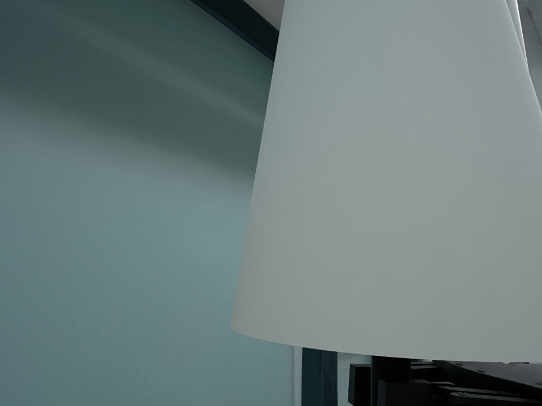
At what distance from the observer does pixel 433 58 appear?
14.4 centimetres

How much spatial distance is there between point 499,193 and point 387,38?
69 millimetres

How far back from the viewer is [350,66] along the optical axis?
0.152m

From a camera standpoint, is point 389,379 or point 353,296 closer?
point 353,296

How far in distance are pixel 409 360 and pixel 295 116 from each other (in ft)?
0.386

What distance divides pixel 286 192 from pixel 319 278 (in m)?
0.037

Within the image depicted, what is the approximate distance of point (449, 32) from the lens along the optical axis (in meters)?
0.148

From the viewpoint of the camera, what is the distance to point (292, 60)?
17.7 cm

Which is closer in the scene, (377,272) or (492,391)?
(377,272)

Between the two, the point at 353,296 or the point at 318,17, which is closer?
the point at 353,296

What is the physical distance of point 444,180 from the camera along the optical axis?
12.8cm

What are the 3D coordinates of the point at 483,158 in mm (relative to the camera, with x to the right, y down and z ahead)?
(70, -15, 131)

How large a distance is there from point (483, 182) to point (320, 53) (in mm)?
80

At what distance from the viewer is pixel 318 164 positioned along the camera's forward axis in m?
0.146

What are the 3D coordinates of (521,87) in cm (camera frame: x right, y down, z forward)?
(9.6, -4.4, 15.1)

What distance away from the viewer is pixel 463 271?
0.118 m

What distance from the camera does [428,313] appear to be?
0.115 metres
